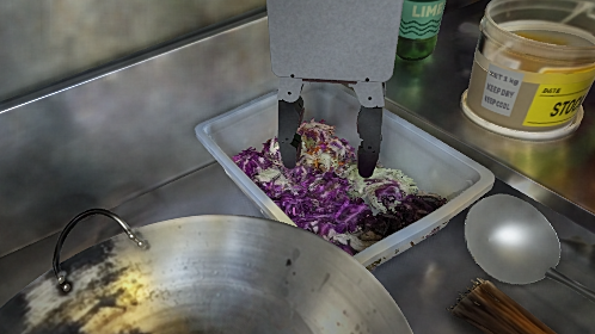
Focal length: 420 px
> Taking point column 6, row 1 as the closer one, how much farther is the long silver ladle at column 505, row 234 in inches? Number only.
5.5
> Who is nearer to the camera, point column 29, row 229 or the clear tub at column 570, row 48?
clear tub at column 570, row 48
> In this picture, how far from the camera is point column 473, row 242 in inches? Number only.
25.6
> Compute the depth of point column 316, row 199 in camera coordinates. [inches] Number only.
27.0
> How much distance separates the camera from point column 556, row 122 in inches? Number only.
25.3
